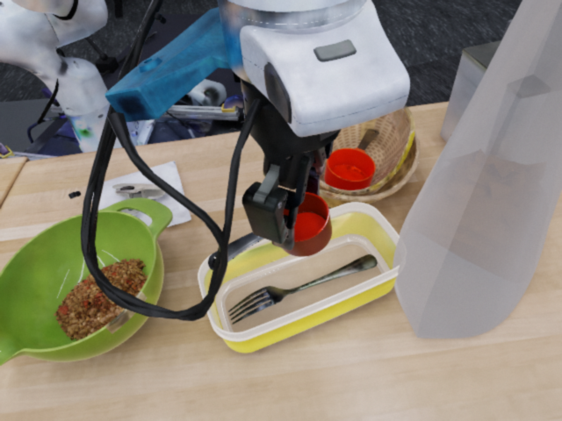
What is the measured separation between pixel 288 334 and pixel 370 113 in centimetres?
31.3

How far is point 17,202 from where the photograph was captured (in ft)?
2.159

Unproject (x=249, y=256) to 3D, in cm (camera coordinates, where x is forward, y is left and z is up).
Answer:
(48.7, 4.0, -5.9)

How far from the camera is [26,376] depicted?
1.472 ft

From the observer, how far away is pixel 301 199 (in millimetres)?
314

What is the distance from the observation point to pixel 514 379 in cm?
39.9

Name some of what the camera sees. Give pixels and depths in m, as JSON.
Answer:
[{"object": "metal fork", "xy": [273, 296], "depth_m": 0.466}]

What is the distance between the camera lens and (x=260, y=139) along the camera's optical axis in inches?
10.69

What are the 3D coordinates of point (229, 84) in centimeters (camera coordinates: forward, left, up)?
(123.7, 16.8, 41.2)

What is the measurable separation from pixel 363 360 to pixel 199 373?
187 millimetres

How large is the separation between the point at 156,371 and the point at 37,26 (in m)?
0.682

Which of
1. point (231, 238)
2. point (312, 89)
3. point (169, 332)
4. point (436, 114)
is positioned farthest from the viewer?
point (436, 114)

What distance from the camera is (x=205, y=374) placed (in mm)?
431

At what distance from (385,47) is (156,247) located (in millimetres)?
346

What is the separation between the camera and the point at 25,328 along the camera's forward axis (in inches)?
17.46

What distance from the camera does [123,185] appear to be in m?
0.620

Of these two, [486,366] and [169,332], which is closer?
[486,366]

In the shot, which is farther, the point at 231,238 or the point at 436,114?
the point at 436,114
